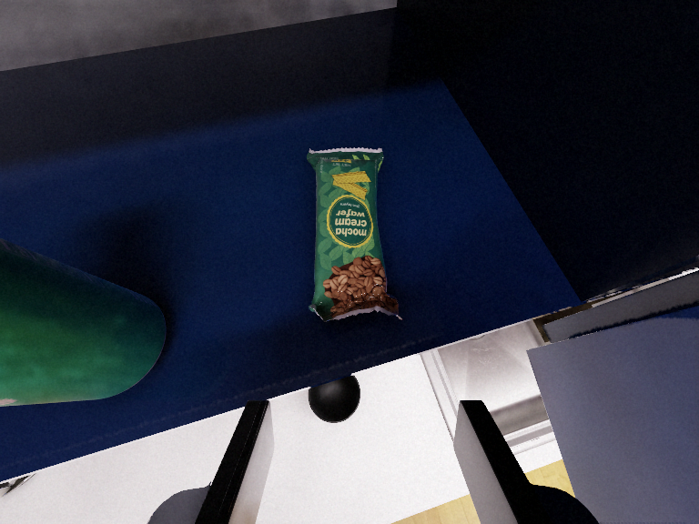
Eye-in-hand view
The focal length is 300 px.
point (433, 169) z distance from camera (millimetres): 224
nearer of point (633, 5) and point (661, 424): point (633, 5)
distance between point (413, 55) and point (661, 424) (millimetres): 316
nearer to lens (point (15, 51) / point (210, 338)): point (210, 338)
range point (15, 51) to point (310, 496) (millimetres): 836
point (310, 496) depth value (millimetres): 665
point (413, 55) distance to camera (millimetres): 279
